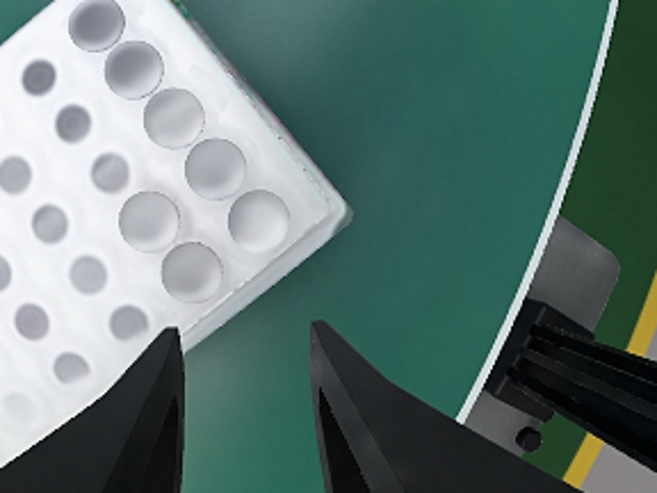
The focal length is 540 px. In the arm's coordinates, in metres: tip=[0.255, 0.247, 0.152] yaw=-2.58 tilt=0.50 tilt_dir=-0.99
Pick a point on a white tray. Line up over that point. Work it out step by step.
White tray: at (30, 213)
Spot straight below the gripper: (246, 297)
Offset right in the image ~ -0.071 m
Offset up in the image ~ 0.032 m
Image right, in the arm's axes = (cos(yaw), sin(yaw)) = (cos(-2.58), sin(-2.58)) = (-0.846, -0.533)
Image up, in the arm's axes = (-sin(yaw), cos(yaw)) = (0.533, -0.846)
Move = offset right * image right + offset up * image up = -0.071 * (-0.846, -0.533) + 0.032 * (0.533, -0.846) = (0.077, 0.011) m
New position = tip + move = (0.255, 0.247) + (0.077, 0.011) = (0.332, 0.258) m
Length of the move = sqrt(0.077**2 + 0.011**2) = 0.078 m
Already lined up (within 0.02 m)? 0.078 >= 0.02, so no
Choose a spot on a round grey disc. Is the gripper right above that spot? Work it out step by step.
Round grey disc: at (192, 261)
Spot straight below the gripper: (246, 297)
Offset right in the image ~ -0.016 m
Offset up in the image ~ 0.015 m
Image right, in the arm's axes = (cos(yaw), sin(yaw)) = (cos(-2.58), sin(-2.58)) = (-0.846, -0.533)
Image up, in the arm's axes = (-sin(yaw), cos(yaw)) = (0.533, -0.846)
Move = offset right * image right + offset up * image up = -0.016 * (-0.846, -0.533) + 0.015 * (0.533, -0.846) = (0.022, -0.004) m
New position = tip + move = (0.255, 0.247) + (0.022, -0.004) = (0.277, 0.243) m
Length of the move = sqrt(0.022**2 + (-0.004)**2) = 0.022 m
Lined up (within 0.02 m)? 0.022 >= 0.02, so no
